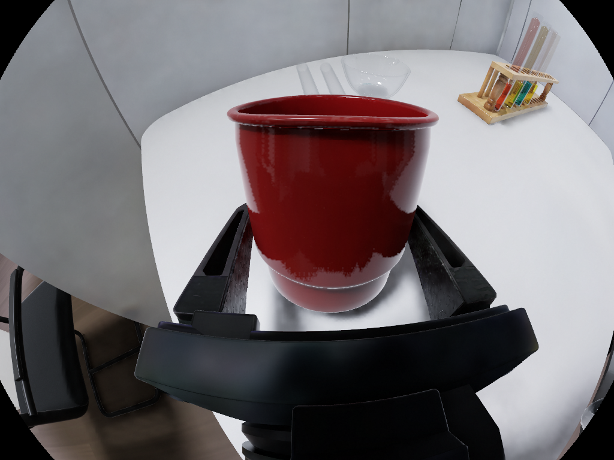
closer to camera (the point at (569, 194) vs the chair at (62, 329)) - The point at (569, 194)
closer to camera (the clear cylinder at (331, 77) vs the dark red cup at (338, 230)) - The dark red cup
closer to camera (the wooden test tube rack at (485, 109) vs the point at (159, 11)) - The point at (159, 11)
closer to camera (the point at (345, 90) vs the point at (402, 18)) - The point at (345, 90)
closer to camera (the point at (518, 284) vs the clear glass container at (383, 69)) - The point at (518, 284)
